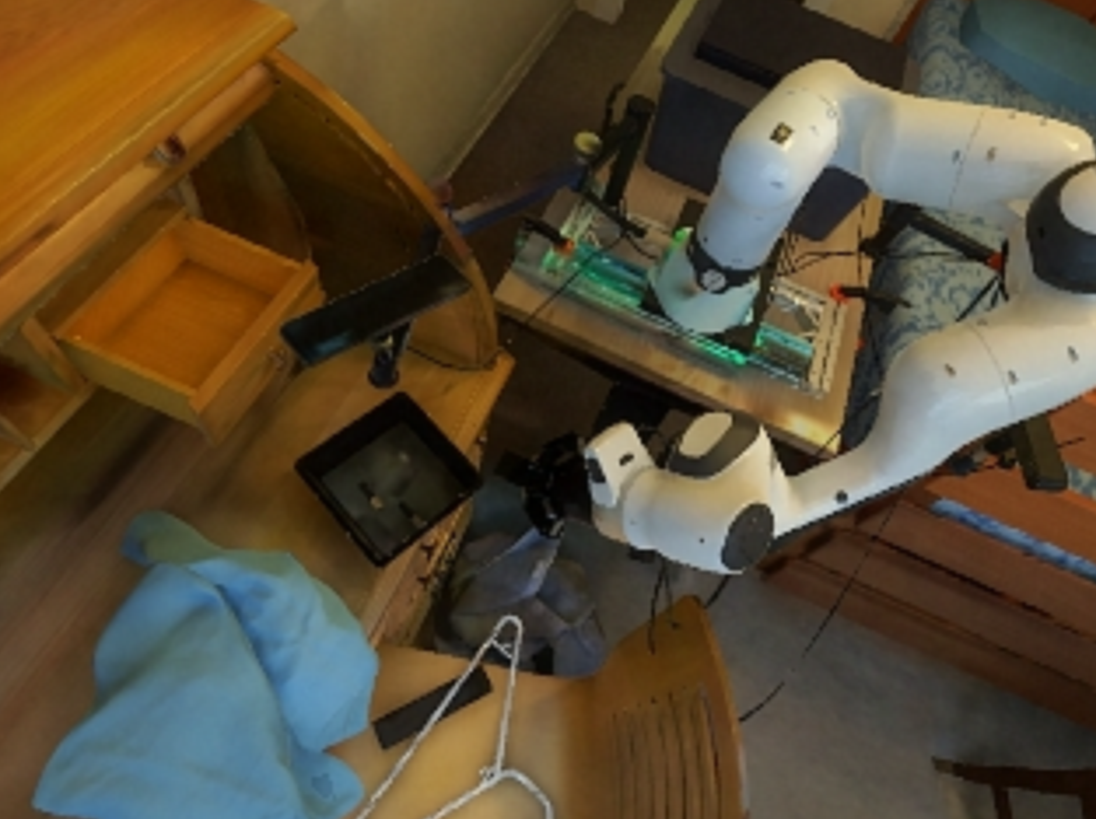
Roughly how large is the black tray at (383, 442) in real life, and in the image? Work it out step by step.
True size ≈ 16.8 cm
Edge pixels: (336, 518), (443, 430)
Apparent size = √((443 − 336)² + (518 − 430)²) = 139 px
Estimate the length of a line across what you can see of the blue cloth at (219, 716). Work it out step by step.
True size ≈ 25.6 cm
Edge pixels: (95, 673), (342, 759)
Apparent size = √((342 − 95)² + (759 − 673)²) = 262 px
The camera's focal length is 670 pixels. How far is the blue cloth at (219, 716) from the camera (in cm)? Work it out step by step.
Distance from the camera = focal length × true size / apparent size = 670 × 25.6 / 262 = 65.5 cm
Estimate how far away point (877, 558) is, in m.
1.443
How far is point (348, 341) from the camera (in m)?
0.573
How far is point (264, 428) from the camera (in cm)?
88.5
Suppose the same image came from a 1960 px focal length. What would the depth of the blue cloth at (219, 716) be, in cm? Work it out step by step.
Distance from the camera = focal length × true size / apparent size = 1960 × 25.6 / 262 = 191.5 cm
